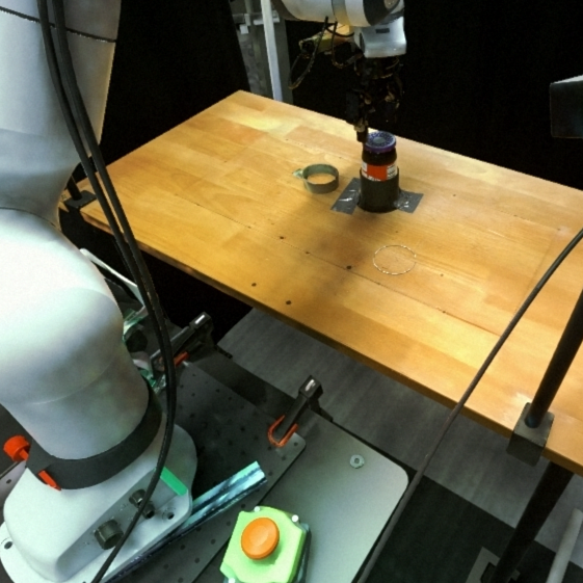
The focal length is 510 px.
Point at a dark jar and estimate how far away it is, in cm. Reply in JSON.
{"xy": [378, 161], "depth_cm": 97.7}
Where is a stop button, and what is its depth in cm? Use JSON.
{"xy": [265, 532], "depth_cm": 54.6}
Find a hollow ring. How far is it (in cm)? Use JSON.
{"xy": [316, 188], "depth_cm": 108.1}
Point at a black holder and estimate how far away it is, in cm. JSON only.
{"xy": [393, 194], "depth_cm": 103.8}
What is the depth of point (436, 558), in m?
1.38
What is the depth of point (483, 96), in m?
1.42
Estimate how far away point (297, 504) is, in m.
0.66
